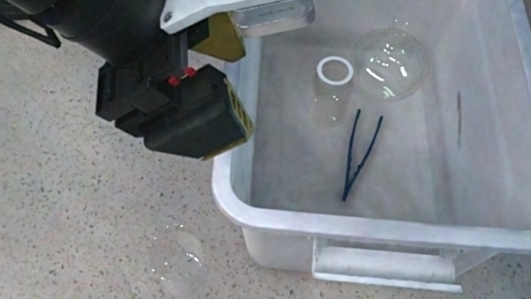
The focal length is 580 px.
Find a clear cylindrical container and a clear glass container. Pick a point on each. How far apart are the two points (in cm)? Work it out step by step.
Clear cylindrical container: at (324, 89), depth ~ 56.1 cm
Clear glass container: at (402, 63), depth ~ 58.1 cm
Gap in the image plane ~ 8.7 cm
Depth gap = 58.1 - 56.1 = 2.0 cm
Straight-line distance = sqrt(gap in the image plane**2 + depth gap**2) = sqrt(8.7**2 + 2.0**2) = 8.9 cm
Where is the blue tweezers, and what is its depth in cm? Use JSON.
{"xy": [354, 178], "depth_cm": 56.1}
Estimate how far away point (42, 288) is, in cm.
53.1
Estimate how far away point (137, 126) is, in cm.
32.9
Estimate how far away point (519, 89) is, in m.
0.436
